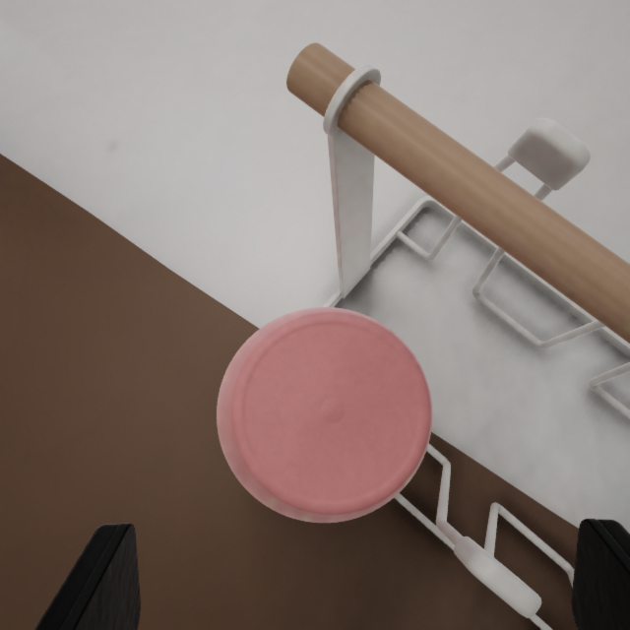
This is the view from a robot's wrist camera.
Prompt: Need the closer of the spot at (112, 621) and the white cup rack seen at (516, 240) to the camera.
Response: the spot at (112, 621)

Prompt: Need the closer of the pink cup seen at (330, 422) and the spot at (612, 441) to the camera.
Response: the pink cup seen at (330, 422)

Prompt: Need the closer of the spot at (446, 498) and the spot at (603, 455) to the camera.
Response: the spot at (446, 498)

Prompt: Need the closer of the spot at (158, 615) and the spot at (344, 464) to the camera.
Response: the spot at (344, 464)

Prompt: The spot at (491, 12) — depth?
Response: about 37.3 cm

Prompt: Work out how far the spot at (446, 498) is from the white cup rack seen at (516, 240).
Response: about 12.9 cm

